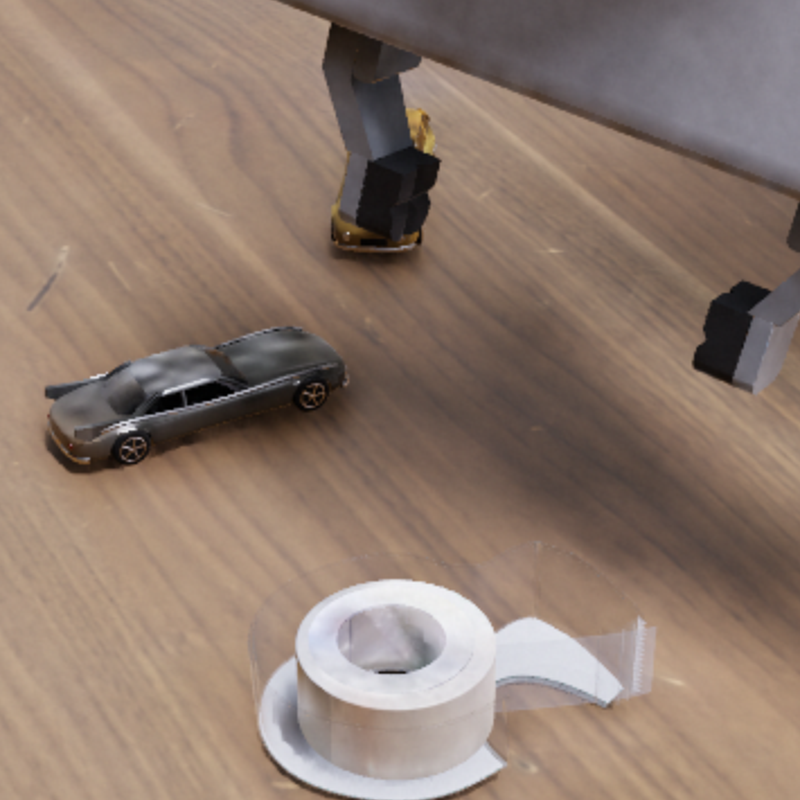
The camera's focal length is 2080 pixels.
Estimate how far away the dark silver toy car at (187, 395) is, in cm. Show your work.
True size ≈ 8.0 cm
Edges: (51, 436), (335, 351)
Size in the image = √((335 - 51)² + (436 - 351)²) = 296 px
Depth = focal length × true size / size in the image = 2080 × 8.0 / 296 = 56.2 cm
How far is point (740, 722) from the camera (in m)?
0.45
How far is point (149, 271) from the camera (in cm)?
61.4
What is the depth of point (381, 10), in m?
0.45
